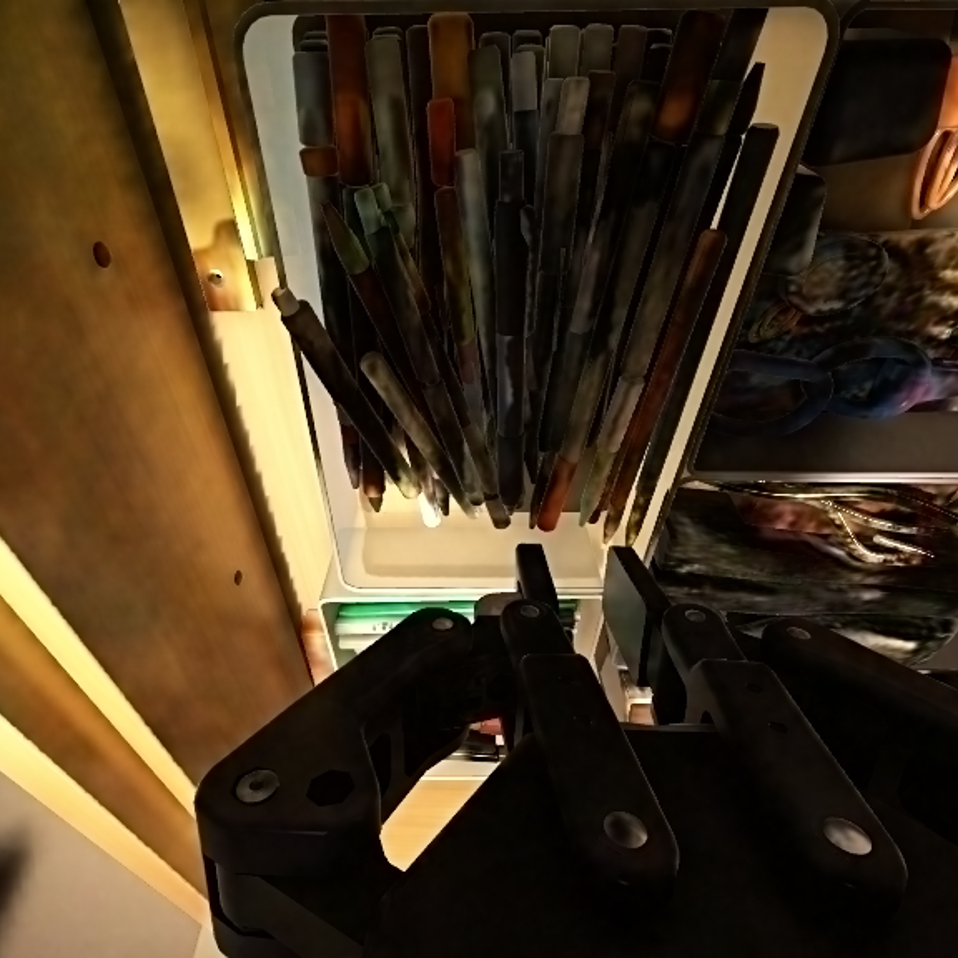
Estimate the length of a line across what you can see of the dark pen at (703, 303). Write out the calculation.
Real span ≈ 17.1 cm
Opposite edges: (625, 528), (766, 123)
Span in the image = √((766 − 625)² + (528 − 123)²) = 429 px
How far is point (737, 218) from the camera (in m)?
0.172
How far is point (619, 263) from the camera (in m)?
0.191
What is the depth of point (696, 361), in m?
0.209
